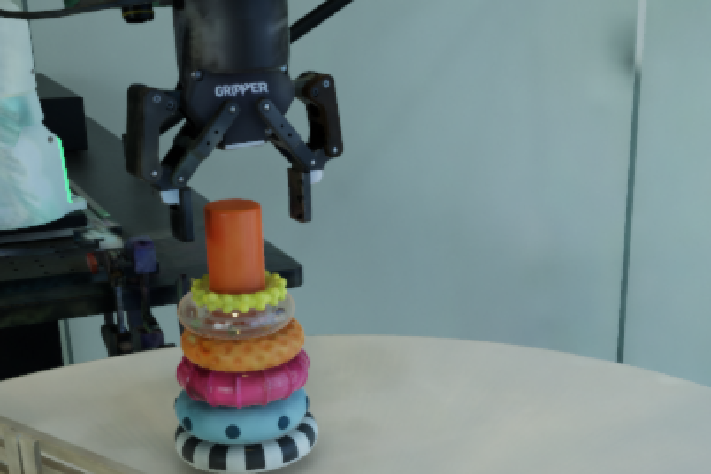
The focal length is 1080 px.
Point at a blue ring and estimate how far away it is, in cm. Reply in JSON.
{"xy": [239, 421], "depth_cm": 76.5}
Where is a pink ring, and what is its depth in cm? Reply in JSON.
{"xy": [206, 388], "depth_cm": 76.0}
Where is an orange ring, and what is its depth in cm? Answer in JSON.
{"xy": [244, 351], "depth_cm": 75.2}
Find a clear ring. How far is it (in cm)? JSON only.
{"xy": [255, 326], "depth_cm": 75.1}
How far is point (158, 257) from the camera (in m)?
1.231
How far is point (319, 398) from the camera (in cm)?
91.8
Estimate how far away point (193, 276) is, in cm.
116.5
